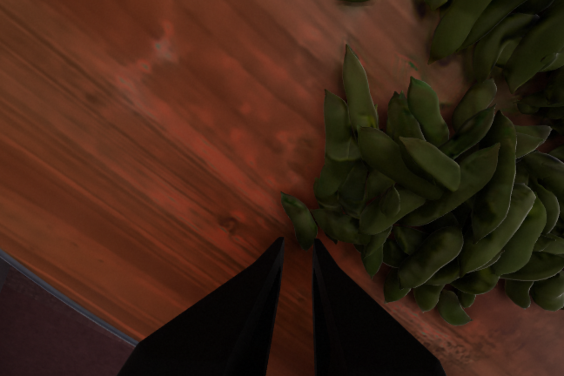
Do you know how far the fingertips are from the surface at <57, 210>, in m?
0.142 m
